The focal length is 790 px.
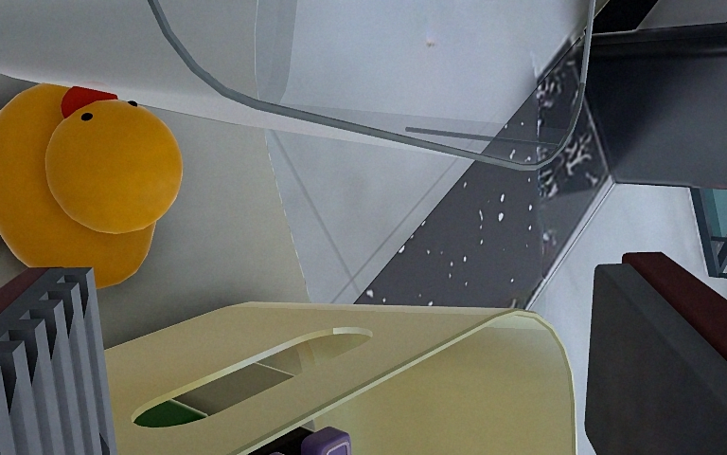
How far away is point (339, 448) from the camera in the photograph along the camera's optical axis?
0.20 meters

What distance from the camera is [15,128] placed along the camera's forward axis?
0.18 meters

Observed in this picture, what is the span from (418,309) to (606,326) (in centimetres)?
12.9

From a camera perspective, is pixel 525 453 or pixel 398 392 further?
pixel 398 392

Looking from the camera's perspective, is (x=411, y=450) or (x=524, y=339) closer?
(x=524, y=339)

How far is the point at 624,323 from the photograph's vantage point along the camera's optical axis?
6.6 centimetres

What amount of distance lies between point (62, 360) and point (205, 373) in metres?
0.11

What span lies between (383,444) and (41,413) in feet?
0.69

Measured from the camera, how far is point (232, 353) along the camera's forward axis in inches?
7.40

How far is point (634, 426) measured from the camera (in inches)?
2.52

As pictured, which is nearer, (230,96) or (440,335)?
(230,96)

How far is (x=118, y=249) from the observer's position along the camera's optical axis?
0.19 m

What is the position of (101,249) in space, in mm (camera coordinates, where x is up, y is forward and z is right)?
(-5, 190, -63)

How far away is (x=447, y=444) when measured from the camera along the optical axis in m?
0.24

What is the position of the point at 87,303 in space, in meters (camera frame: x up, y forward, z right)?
(-0.007, 0.072, -0.025)

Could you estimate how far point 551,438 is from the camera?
0.22m
